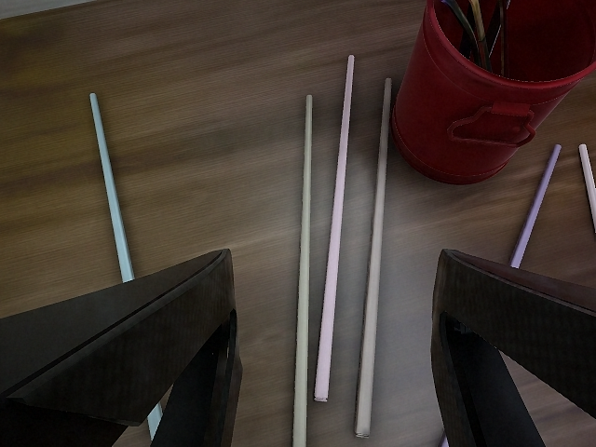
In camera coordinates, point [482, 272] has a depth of 6.2 centimetres.
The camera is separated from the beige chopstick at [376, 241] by 28.7 centimetres.
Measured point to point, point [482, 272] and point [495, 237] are 25.5 centimetres apart.
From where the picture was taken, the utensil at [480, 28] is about 23.6 centimetres away.
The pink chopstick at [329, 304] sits 27.3 centimetres from the camera.
